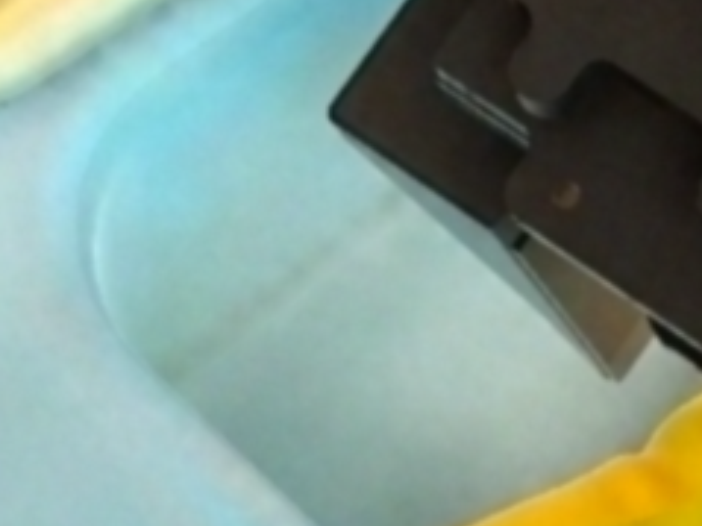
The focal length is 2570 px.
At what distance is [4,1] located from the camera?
0.281 metres

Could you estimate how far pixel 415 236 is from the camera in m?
0.352

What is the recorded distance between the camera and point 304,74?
31.2cm

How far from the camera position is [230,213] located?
1.050 feet

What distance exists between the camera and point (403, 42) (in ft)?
0.815

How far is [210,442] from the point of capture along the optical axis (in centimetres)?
26.4

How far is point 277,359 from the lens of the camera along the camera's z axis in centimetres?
33.8
